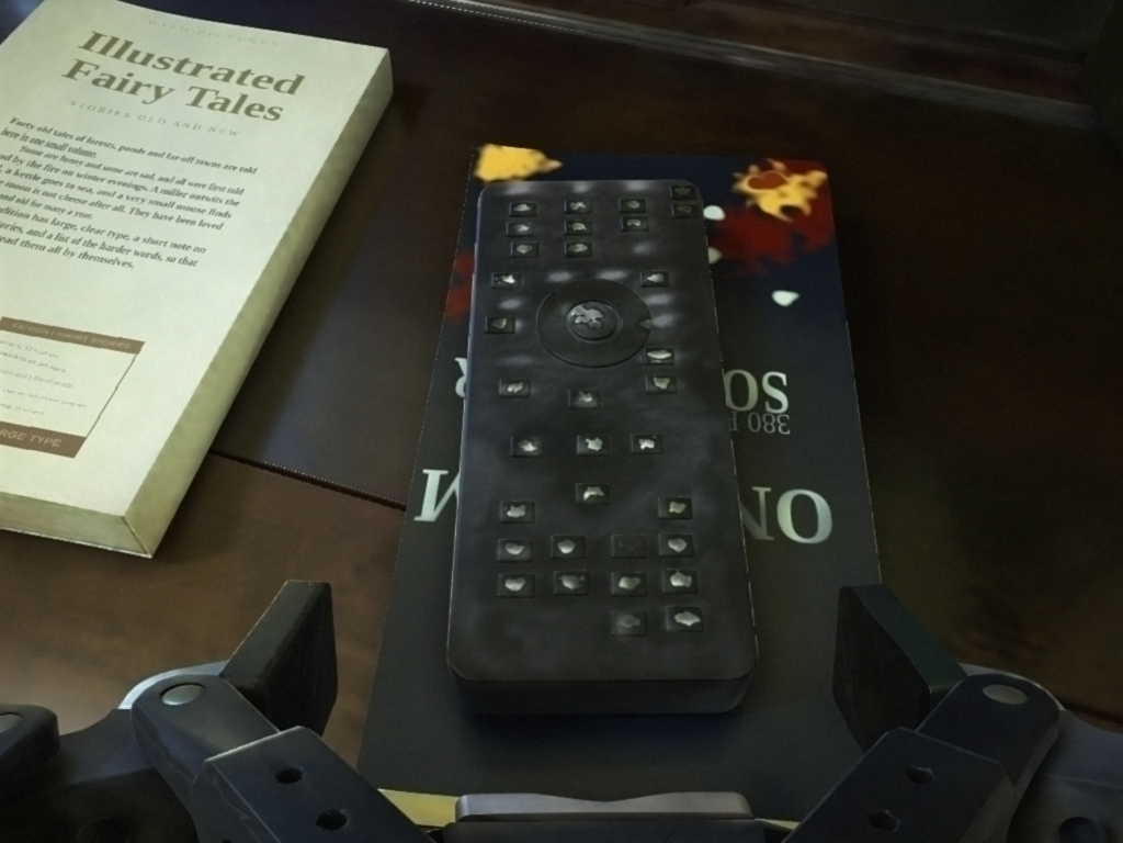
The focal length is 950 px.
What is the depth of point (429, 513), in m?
0.22
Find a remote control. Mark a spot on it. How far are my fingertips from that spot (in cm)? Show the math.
Where the fingertips would meet: pixel (584, 603), depth ≈ 17.3 cm
Remote control: pixel (541, 579), depth ≈ 18.5 cm
Ahead = object depth − fingertip depth = 18.5 − 17.3 = 1.2 cm
Right of the fingertips ≈ -0.8 cm
Down from the fingertips ≈ -0.3 cm
Straight-line distance = √(ahead² + right² + down²) = √(1.2² + (-0.8)² + (-0.3)²) = 1.5 cm
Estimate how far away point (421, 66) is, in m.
0.37
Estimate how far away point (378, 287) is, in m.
0.30
